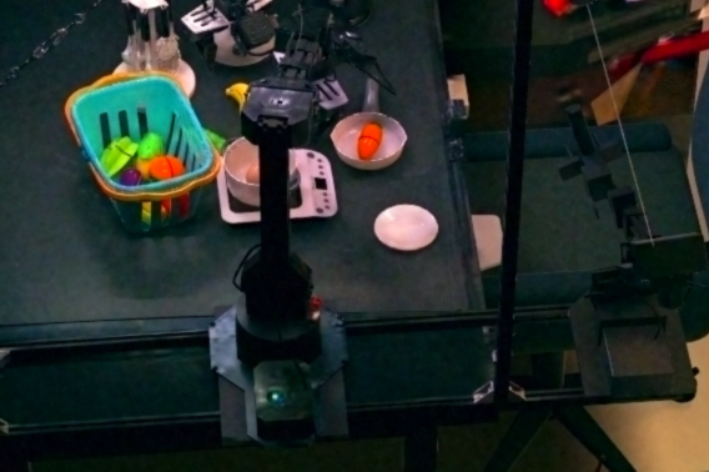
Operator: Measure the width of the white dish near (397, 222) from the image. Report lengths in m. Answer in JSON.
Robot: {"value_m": 0.10}
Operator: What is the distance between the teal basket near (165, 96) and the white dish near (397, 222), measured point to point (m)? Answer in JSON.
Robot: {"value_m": 0.42}
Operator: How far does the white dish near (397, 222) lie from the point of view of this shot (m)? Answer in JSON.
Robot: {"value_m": 4.42}
